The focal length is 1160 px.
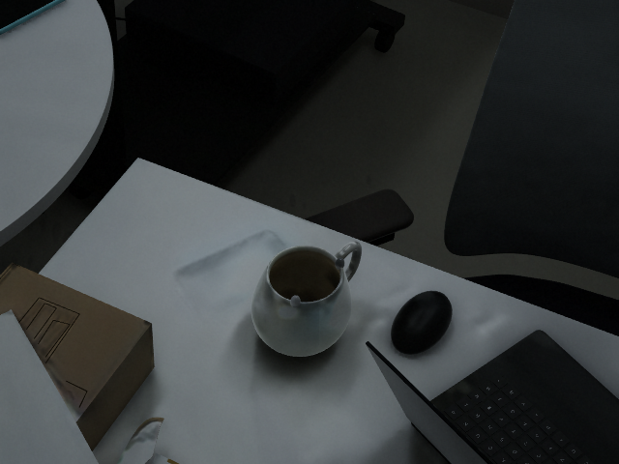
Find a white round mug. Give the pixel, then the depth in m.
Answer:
[290,305], 1.264 m

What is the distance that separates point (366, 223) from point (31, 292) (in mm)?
489

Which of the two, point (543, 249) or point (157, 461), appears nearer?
point (157, 461)

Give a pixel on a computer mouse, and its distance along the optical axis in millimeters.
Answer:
(430, 313), 1356 millimeters

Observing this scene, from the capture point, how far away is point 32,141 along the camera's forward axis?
1552mm

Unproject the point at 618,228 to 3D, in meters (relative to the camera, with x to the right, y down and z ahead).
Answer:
(0.426, -0.005, 1.602)

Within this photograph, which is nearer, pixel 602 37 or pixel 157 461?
pixel 157 461

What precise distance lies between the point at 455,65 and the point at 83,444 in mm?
1959

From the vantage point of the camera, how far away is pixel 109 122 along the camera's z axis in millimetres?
2314

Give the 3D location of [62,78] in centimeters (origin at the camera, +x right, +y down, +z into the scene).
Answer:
(-34.9, -21.7, 164.3)

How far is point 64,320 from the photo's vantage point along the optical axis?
4.105 feet

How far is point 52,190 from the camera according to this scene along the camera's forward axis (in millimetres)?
1498

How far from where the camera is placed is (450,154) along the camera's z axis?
8.800 ft

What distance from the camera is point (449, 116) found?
277.2cm

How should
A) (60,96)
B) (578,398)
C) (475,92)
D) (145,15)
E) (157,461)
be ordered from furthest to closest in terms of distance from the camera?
1. (475,92)
2. (145,15)
3. (60,96)
4. (578,398)
5. (157,461)

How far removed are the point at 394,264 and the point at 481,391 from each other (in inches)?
8.49

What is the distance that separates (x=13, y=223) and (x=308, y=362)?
41.8 centimetres

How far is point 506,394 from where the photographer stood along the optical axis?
1.30m

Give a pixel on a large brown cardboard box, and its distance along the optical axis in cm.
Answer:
[96, 372], 120.7 cm

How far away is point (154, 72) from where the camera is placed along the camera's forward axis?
264.2 cm
